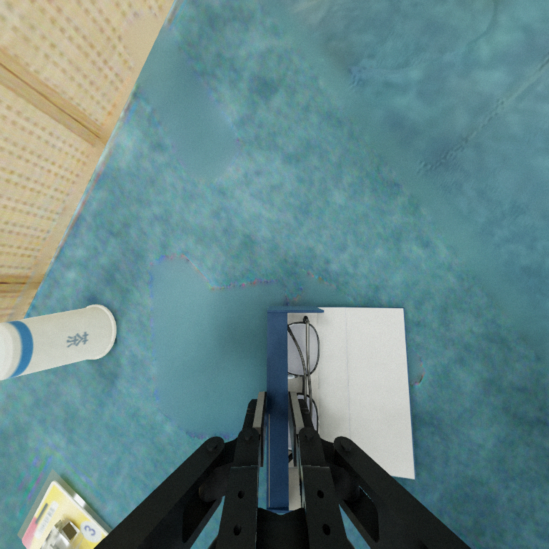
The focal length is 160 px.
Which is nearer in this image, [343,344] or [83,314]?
[343,344]

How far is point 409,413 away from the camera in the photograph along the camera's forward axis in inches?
5.86

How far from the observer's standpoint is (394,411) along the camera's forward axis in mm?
151

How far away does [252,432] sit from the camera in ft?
0.305

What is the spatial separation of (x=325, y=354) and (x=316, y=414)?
0.055 metres

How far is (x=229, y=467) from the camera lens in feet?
0.265

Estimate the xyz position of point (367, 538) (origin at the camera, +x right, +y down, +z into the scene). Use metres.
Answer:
(0.039, 0.111, 0.068)

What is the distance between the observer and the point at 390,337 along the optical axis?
156 millimetres

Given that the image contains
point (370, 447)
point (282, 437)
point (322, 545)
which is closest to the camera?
point (322, 545)

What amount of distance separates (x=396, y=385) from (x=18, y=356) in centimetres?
35.2

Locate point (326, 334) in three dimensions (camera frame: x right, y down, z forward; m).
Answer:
(0.052, 0.061, 0.162)

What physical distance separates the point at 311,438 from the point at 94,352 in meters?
0.272

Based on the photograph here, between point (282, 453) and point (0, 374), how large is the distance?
0.255 meters

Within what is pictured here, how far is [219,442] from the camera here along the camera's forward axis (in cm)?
8.7

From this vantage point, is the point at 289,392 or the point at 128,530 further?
the point at 289,392

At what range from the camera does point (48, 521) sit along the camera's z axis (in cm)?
20.3

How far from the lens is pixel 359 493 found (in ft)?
0.260
